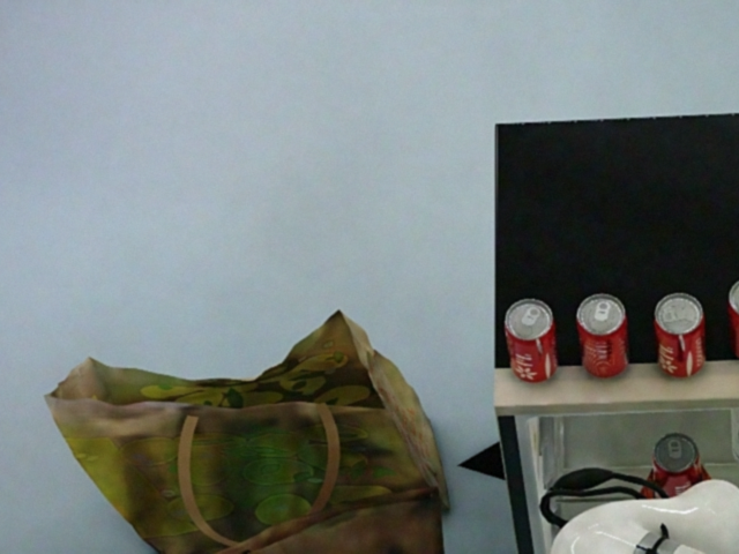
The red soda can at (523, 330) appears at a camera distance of 3.69 m.
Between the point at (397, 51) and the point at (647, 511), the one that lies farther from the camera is the point at (397, 51).
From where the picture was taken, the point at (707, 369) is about 3.75 m away.
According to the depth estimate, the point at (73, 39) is 5.12 m from the camera.
